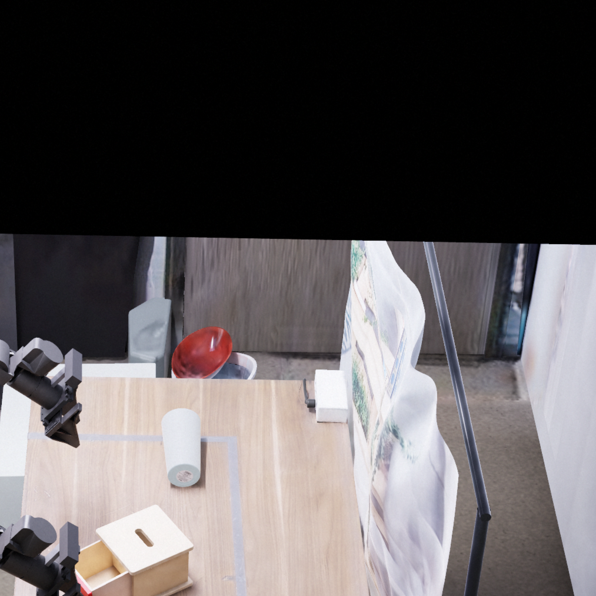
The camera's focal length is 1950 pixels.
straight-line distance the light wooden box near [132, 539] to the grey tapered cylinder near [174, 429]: 0.4 m
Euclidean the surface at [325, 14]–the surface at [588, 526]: 2.7 m
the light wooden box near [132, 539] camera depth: 4.0 m
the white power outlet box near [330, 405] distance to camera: 4.5 m
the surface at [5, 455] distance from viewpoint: 5.3 m
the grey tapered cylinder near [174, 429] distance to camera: 4.3 m
